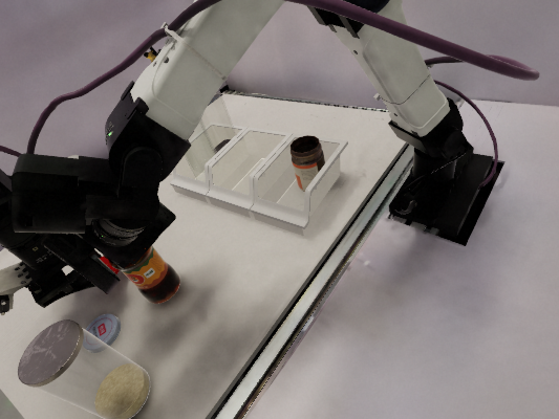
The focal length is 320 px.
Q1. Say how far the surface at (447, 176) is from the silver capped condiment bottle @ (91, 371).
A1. Roughly 0.557 metres.

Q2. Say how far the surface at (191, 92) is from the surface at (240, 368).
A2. Roughly 0.354 metres.

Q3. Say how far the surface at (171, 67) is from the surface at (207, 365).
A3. Roughly 0.383 metres.

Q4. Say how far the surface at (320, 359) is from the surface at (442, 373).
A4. Roughly 0.139 metres.

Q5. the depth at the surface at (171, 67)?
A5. Maybe 0.264 metres.

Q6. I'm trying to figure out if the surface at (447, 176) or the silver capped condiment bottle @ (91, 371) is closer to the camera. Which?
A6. The silver capped condiment bottle @ (91, 371) is nearer.

